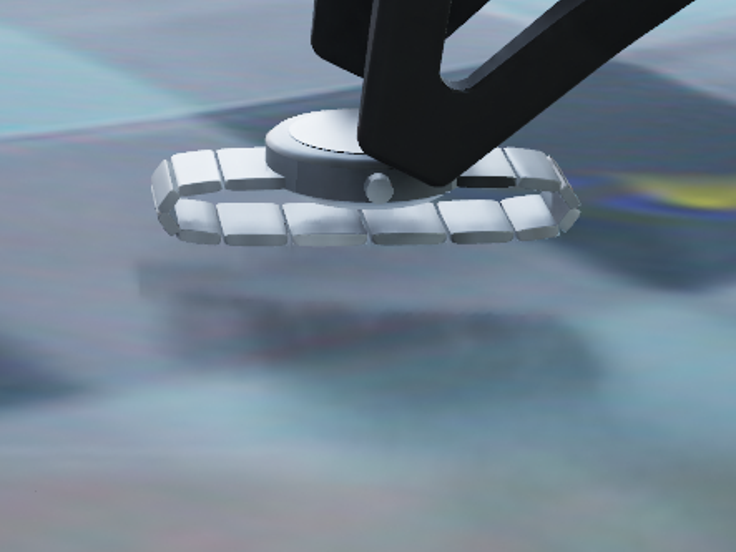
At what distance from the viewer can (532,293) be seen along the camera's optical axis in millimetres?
557

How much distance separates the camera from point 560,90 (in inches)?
20.08

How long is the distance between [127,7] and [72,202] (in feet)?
0.46

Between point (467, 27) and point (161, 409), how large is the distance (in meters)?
0.23

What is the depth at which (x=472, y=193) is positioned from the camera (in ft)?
1.98

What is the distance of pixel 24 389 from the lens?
0.50 m

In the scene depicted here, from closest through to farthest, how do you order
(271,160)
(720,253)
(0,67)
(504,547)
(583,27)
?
(504,547) < (583,27) < (271,160) < (720,253) < (0,67)

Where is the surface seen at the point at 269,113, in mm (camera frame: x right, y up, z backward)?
(-18, 29, -639)

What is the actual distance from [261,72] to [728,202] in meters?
0.10

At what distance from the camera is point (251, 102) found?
0.65m

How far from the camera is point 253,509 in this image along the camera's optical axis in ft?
1.51

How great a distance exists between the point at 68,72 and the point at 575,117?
94mm

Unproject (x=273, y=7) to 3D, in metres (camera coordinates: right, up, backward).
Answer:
(-0.019, 0.054, -0.717)

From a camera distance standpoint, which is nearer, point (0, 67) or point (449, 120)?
point (449, 120)

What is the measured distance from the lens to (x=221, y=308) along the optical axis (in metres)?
0.54

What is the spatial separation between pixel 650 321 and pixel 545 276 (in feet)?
0.08

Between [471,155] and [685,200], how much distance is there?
99 millimetres

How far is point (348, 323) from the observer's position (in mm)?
537

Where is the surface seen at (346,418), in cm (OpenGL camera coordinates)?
(-0.3, -2.0, -49.7)

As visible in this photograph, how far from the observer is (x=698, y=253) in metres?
0.58

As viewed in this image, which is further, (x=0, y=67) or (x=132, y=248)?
(x=0, y=67)

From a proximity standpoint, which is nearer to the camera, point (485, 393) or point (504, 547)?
point (504, 547)

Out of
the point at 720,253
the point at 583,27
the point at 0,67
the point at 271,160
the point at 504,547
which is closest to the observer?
the point at 504,547
